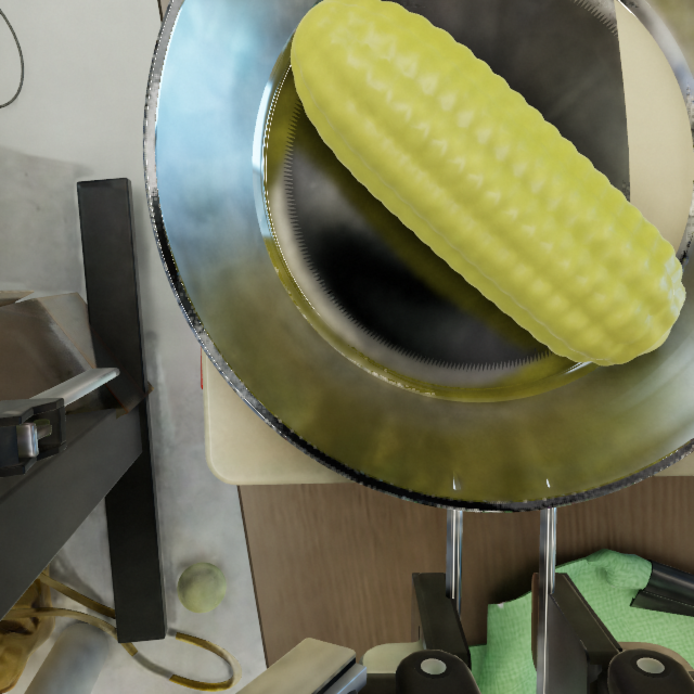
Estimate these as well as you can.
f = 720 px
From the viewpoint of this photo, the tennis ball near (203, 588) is 37.0 inches away.
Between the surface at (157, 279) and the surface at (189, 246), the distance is 33.3 inches.
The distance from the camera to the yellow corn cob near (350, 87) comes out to 4.9 inches.
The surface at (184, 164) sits 5.4 inches from the camera.
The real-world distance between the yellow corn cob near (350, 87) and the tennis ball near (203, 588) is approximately 35.8 inches.
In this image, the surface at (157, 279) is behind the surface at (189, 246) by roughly 32.0 inches.
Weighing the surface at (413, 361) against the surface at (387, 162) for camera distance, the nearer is the surface at (387, 162).
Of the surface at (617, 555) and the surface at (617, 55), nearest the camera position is the surface at (617, 55).
